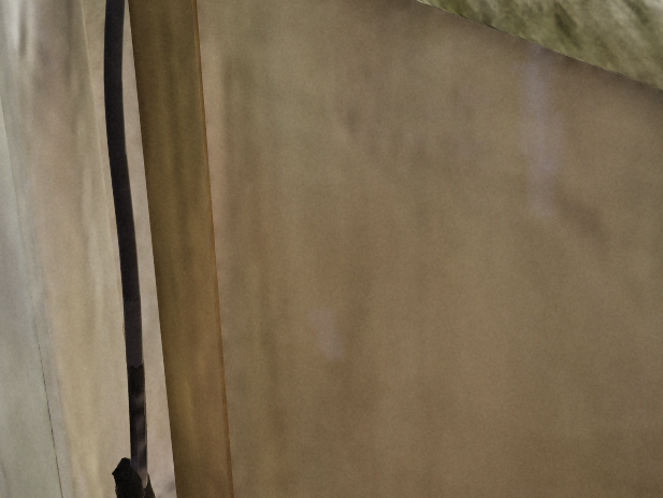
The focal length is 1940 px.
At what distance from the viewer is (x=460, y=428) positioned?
0.892 metres

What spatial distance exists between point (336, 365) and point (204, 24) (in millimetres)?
176

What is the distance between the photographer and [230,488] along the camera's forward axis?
1049 millimetres

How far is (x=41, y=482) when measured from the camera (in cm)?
101.6

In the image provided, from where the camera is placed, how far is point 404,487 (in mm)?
942

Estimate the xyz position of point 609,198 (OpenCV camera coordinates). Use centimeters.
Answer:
(10.9, -2.0, 76.3)

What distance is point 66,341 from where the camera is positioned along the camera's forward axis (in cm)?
94.9

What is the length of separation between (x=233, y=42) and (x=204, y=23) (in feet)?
0.059

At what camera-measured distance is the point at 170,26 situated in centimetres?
89.8

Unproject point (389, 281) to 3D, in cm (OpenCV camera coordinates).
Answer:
(2.6, 1.5, 87.7)

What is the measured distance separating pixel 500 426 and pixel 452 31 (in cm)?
19.3

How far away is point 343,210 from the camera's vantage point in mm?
876

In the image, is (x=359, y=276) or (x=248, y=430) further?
(x=248, y=430)

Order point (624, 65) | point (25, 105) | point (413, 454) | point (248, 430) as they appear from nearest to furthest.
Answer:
point (624, 65) < point (25, 105) < point (413, 454) < point (248, 430)

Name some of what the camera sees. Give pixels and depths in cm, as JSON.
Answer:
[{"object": "black power cord", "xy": [116, 168], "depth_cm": 83.6}]

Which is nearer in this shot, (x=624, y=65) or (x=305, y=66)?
(x=624, y=65)

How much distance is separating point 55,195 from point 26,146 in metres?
0.035

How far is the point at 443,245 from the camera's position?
0.841 meters
